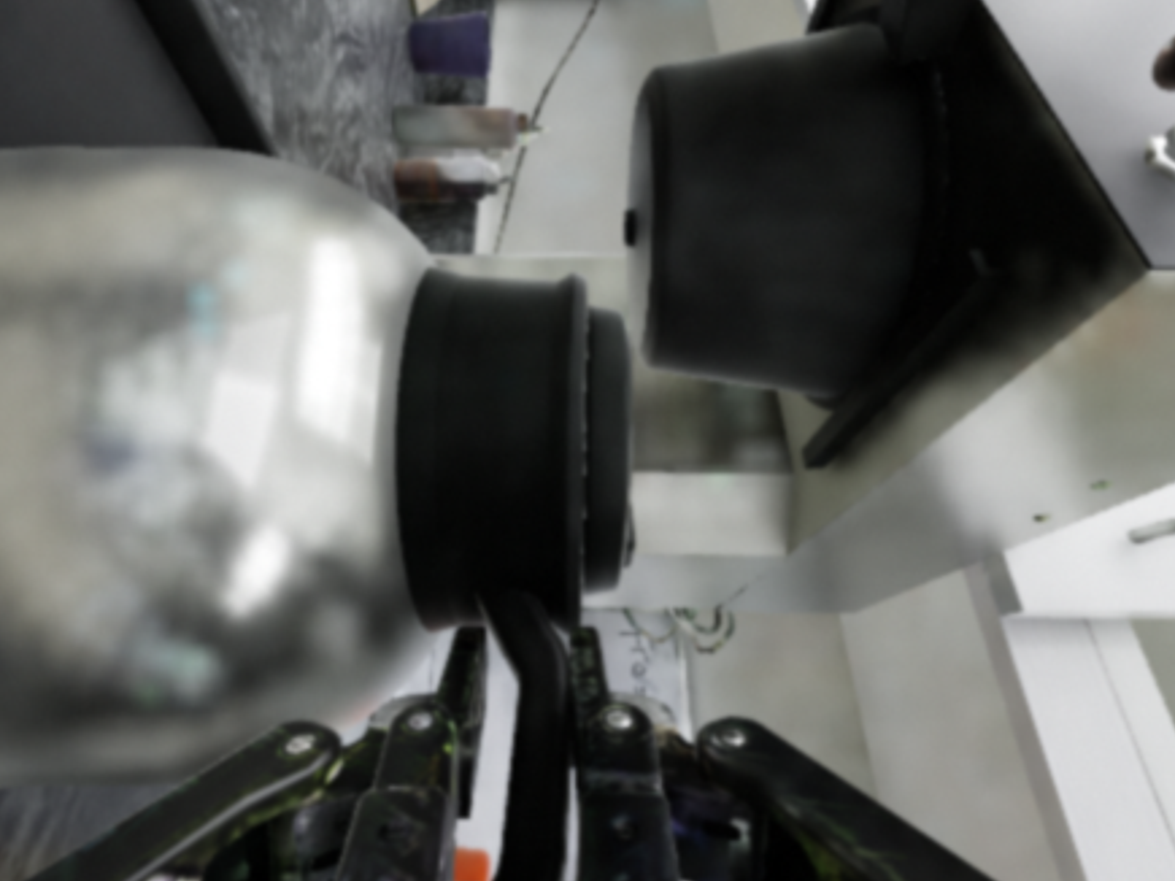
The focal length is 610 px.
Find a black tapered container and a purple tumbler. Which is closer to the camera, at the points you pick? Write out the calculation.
Black tapered container: pixel (779, 198), depth ≈ 20.3 cm
Purple tumbler: pixel (438, 47), depth ≈ 89.0 cm
Compare the depths: 20.3 < 89.0
Closer: black tapered container
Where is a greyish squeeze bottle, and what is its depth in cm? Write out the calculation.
Position in the image: (511, 125)
Opposite edges: (391, 125), (550, 130)
Size in pixels = √((550 - 391)² + (130 - 125)²) = 159 px
Real size ≈ 20.9 cm
Distance = focal length × real size / size in pixels = 610 × 20.9 / 159 = 80.2 cm
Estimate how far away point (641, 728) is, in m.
0.104
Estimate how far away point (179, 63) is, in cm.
31.2
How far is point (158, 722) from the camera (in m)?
0.111
